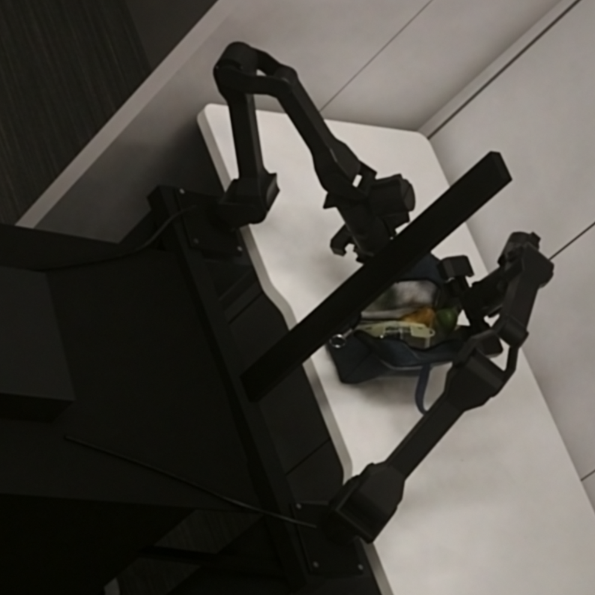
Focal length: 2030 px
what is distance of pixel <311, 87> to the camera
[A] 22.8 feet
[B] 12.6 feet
B
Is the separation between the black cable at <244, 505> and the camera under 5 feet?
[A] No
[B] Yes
A
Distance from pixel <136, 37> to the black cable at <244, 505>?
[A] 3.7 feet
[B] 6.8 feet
B
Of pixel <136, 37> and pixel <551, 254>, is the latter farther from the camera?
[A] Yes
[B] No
B
